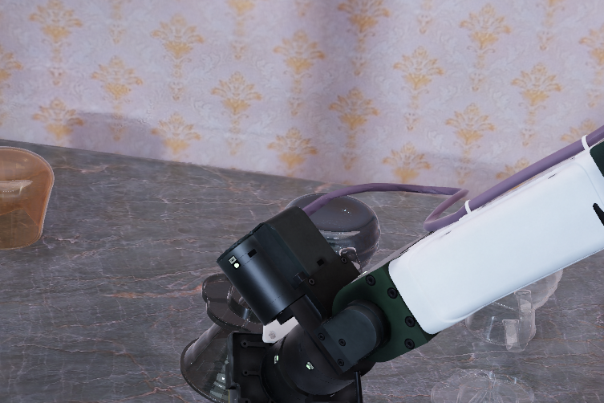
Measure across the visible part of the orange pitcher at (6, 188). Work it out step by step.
Real size ≈ 11.1 cm
Edges: (6, 146), (6, 249)
Size in the image = 249 - 146 = 103 px
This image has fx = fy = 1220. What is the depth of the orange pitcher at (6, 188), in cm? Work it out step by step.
Depth = focal length * real size / size in the image = 1220 * 11.1 / 103 = 131.5 cm
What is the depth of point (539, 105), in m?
1.478
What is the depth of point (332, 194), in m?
0.938
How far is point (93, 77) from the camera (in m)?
1.457
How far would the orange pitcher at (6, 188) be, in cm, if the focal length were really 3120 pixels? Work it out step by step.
Depth = focal length * real size / size in the image = 3120 * 11.1 / 103 = 336.2 cm
